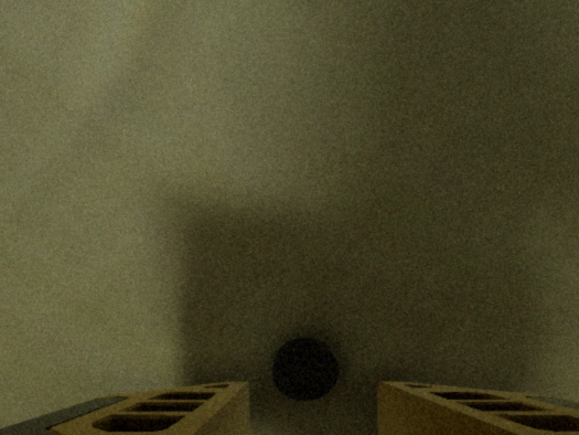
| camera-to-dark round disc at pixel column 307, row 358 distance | 107 mm |
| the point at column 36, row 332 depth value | 105 mm |
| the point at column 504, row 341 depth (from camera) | 112 mm |
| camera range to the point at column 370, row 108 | 90 mm |
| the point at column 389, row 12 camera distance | 83 mm |
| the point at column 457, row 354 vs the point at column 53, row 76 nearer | the point at column 53, row 76 |
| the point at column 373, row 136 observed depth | 92 mm |
